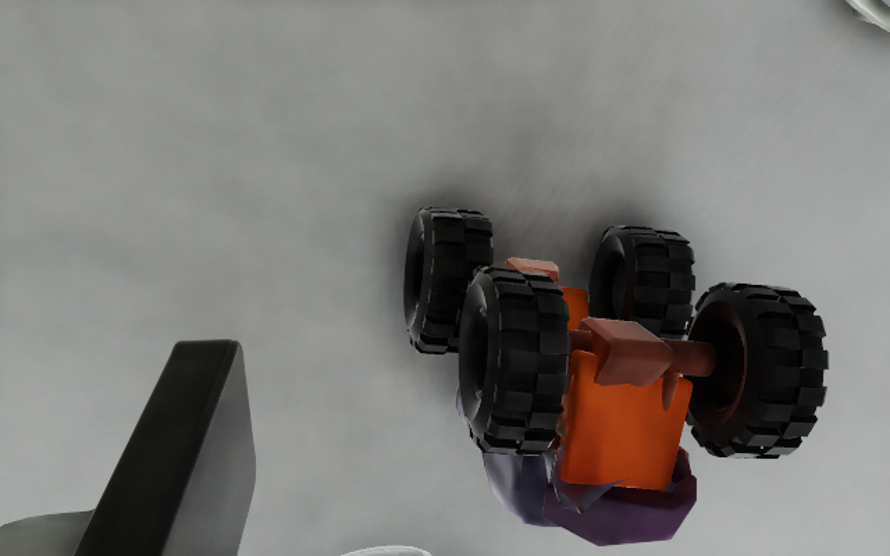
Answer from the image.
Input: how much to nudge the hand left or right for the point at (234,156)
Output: Left 5.6 centimeters
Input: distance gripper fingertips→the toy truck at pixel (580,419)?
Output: 2.1 centimeters
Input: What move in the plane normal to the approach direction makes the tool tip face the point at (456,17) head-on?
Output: Left 1.5 centimeters, then up 2.8 centimeters
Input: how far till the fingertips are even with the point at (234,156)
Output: 6.0 centimeters
